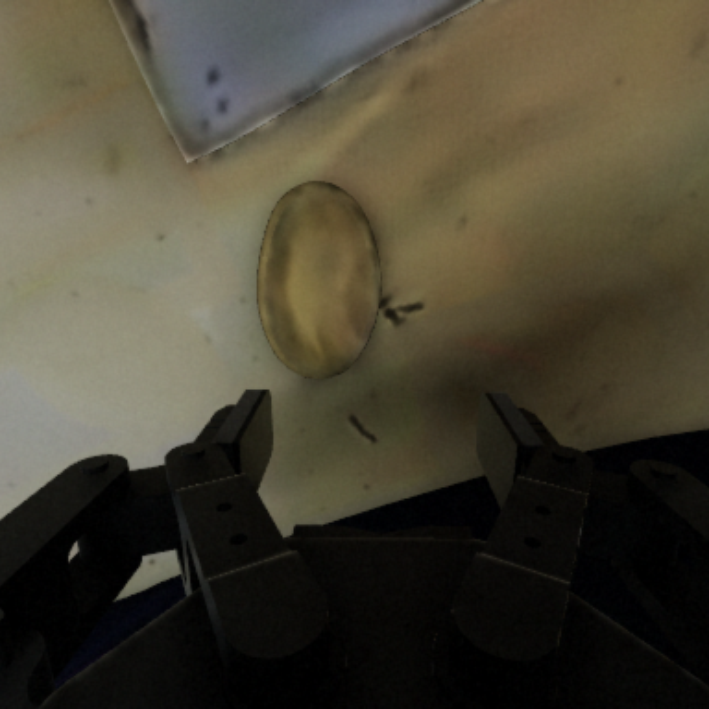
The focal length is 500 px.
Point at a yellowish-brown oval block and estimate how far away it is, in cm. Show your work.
Location: (305, 257)
Edge pixels: (319, 180), (319, 378)
Size in pixels = 378 − 180 = 198 px
True size ≈ 7.5 cm
Distance = focal length × true size ÷ size in pixels = 500 × 7.5 ÷ 198 = 18.9 cm
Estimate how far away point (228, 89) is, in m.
0.171
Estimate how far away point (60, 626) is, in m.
0.083
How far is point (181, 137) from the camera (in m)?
0.176
